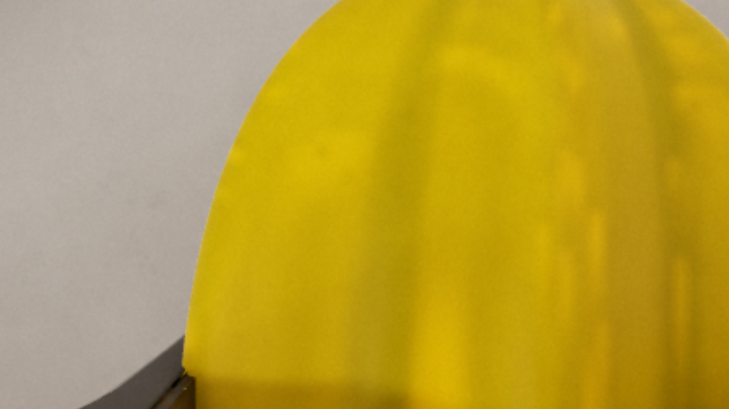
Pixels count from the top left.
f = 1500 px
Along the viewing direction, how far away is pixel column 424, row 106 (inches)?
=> about 5.2 in
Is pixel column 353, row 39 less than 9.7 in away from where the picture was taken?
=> yes
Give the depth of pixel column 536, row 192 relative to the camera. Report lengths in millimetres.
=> about 123 mm
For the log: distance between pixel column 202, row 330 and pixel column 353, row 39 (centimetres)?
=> about 3.0 cm
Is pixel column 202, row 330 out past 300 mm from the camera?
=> no
